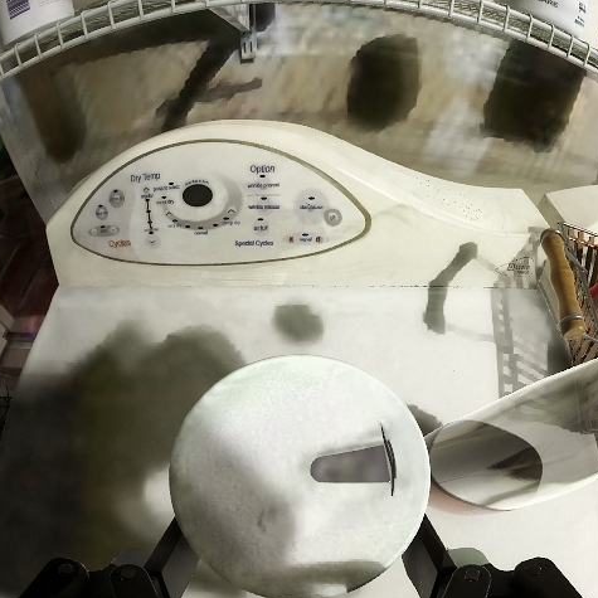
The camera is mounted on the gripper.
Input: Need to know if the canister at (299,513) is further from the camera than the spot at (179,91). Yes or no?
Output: no
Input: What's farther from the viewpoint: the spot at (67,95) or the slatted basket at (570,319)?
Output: the spot at (67,95)
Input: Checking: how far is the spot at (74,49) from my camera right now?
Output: 35.6 centimeters
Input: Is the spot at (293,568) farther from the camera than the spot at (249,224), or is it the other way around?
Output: the spot at (249,224)
